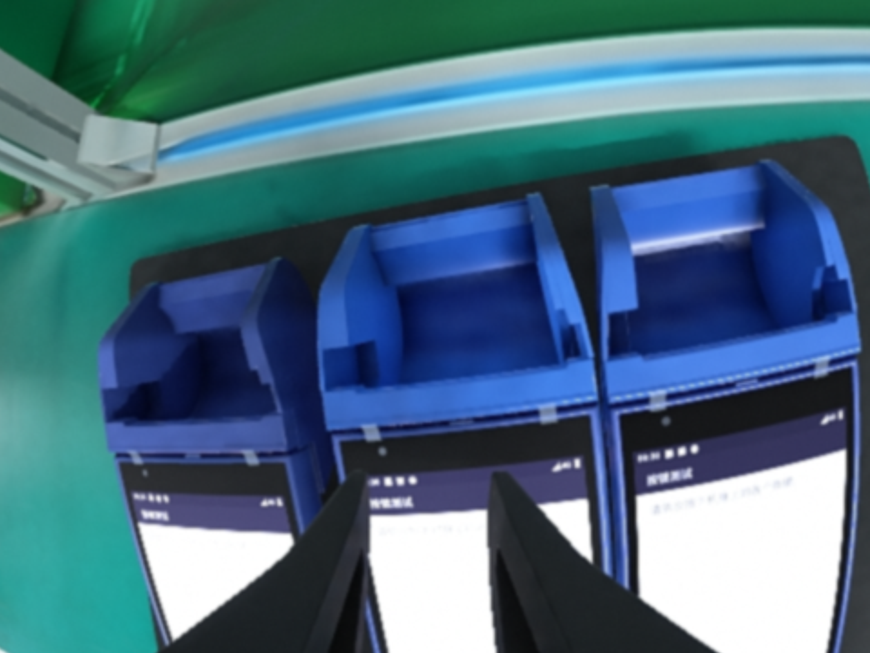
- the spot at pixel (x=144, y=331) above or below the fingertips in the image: above
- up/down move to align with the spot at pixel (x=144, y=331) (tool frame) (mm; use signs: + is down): 22
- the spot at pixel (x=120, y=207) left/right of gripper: left
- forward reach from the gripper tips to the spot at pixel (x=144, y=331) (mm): 99
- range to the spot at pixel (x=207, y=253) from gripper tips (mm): 189
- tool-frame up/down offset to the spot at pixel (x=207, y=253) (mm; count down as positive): 12
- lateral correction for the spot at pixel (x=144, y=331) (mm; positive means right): -110
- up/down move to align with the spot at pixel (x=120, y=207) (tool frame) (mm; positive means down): -1
